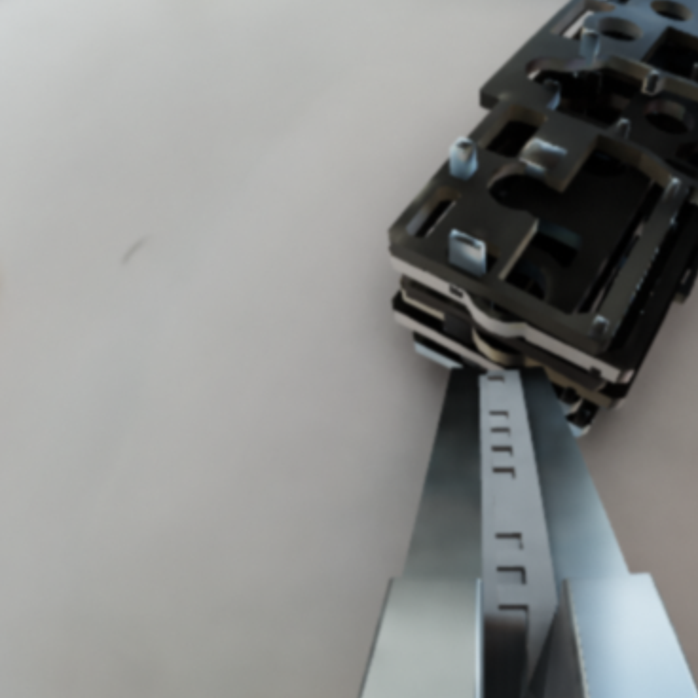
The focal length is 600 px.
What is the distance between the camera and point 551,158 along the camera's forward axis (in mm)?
84

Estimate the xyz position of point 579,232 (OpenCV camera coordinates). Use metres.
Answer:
(0.033, -0.018, 0.082)

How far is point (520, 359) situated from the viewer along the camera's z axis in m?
0.085

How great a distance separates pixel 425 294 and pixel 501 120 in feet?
0.109

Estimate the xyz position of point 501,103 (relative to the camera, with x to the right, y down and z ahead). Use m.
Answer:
(0.024, -0.041, 0.092)

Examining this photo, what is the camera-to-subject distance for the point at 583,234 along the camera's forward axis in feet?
0.268

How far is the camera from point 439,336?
0.304 feet

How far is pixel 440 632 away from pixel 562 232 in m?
0.068

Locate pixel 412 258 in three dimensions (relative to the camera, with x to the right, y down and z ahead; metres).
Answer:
(0.009, -0.012, 0.082)

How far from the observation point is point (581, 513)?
0.044 m

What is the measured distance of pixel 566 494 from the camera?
4.7 cm

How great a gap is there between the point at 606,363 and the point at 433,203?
0.034 meters

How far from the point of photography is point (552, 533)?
42 mm

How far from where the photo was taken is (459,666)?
28 millimetres

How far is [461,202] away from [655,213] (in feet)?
0.092

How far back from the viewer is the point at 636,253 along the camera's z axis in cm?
7.4

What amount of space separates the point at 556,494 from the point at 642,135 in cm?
7.2
